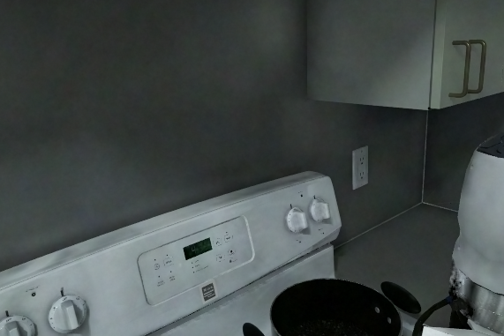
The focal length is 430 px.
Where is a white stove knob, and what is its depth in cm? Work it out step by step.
Position in the image: (71, 314)
Endpoints: (54, 300), (80, 326)
Size in pixels = sqrt((80 - 54)**2 + (326 - 300)**2) = 37 px
Actual size ~ 5.4 cm
Distance = focal length * actual size / size in pixels = 430 * 5.4 / 37 = 62.8 cm
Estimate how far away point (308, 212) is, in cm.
93.6
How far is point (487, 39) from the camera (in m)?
0.884
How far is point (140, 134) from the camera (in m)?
0.763
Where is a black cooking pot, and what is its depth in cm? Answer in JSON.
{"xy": [314, 302], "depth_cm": 86.0}
